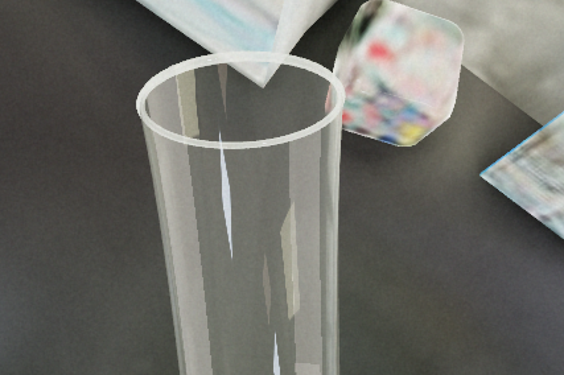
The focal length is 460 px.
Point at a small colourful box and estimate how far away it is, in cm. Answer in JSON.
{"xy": [396, 93], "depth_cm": 17.9}
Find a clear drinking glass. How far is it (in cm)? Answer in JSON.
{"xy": [237, 350], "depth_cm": 8.0}
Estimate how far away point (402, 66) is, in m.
0.181
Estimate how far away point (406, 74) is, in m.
0.180
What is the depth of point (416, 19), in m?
0.187
